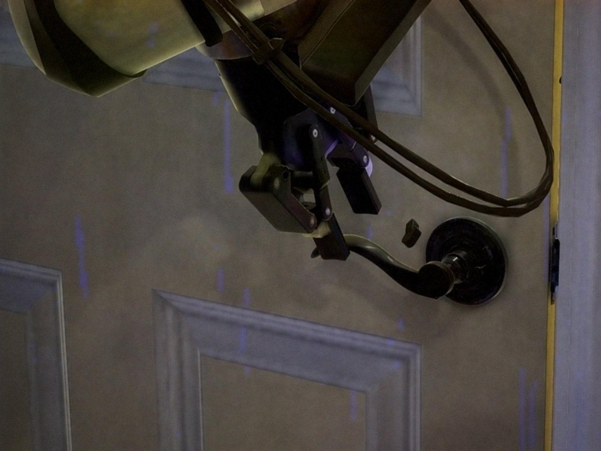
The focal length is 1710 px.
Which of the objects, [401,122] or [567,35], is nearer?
[567,35]

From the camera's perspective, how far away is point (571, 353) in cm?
118.9

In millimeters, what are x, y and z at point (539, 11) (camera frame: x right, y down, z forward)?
(160, -143, 1149)

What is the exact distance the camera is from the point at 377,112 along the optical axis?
4.069 ft

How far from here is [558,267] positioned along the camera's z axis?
1180 mm

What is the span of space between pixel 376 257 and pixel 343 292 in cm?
9.8

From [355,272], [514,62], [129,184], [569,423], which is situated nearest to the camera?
[514,62]

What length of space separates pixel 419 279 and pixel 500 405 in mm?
124

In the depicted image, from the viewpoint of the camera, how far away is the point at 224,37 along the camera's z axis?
3.499 ft

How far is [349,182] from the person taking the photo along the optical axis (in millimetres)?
1203

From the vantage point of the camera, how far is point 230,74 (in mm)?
1098

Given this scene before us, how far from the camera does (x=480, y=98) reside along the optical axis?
1190 mm

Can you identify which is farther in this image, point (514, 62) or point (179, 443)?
point (179, 443)

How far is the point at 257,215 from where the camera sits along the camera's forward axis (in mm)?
1324

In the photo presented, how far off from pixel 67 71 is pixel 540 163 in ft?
1.231

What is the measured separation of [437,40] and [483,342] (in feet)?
0.725

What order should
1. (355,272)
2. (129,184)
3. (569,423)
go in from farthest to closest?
1. (129,184)
2. (355,272)
3. (569,423)

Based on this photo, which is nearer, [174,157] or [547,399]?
[547,399]

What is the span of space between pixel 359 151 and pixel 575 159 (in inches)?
5.82

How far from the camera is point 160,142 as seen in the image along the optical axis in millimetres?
1360

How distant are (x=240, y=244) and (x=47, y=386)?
278 millimetres

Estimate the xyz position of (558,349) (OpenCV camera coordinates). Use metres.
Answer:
(0.180, 0.087, 1.198)

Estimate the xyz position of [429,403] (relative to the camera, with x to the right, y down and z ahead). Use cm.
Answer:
(9.6, 13.3, 127.9)
